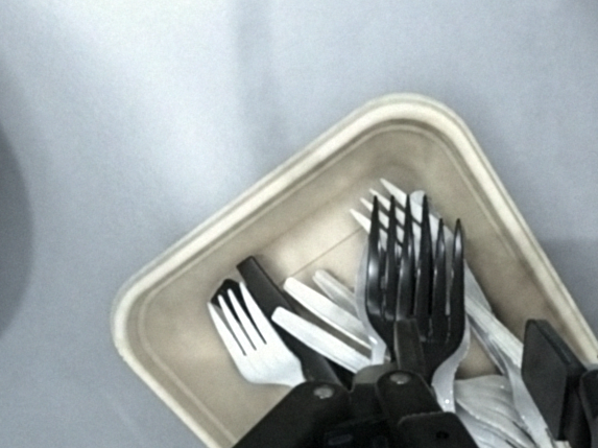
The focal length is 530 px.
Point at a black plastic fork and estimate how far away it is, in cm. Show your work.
Pixel: (440, 337)
Edges: (395, 303), (464, 303)
Span in pixels = 464 - 395 = 69 px
Real span ~ 2.7 cm
Distance = focal length * real span / span in pixels = 530 * 2.7 / 69 = 20.7 cm
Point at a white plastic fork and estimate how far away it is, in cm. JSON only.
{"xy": [498, 395], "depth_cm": 24.0}
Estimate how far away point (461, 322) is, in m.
0.209
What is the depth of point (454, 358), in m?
0.240
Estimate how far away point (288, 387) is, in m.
0.254
